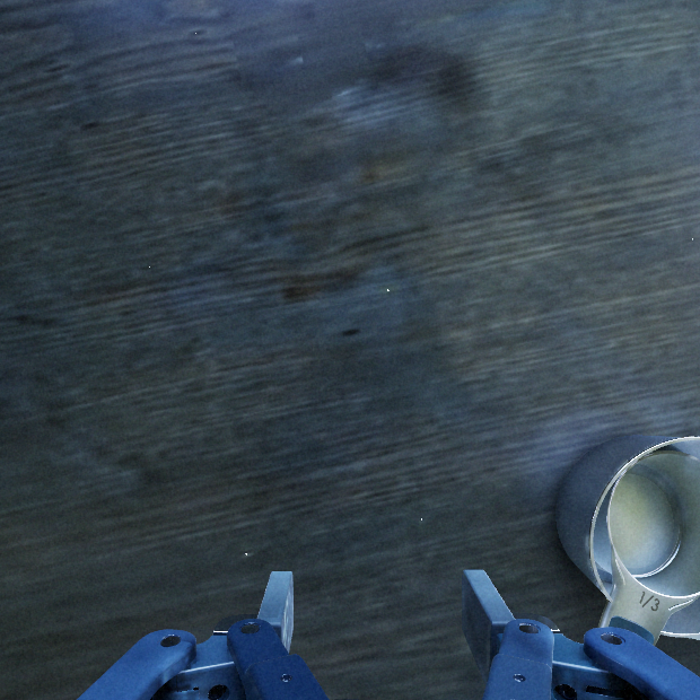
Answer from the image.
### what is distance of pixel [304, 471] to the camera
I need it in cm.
~25.4 centimetres

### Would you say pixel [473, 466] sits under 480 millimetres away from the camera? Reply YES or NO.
YES

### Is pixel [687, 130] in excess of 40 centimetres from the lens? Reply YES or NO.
NO

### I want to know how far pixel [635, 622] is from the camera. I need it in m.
~0.206 metres

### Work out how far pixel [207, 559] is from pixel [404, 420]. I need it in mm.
~123 millimetres

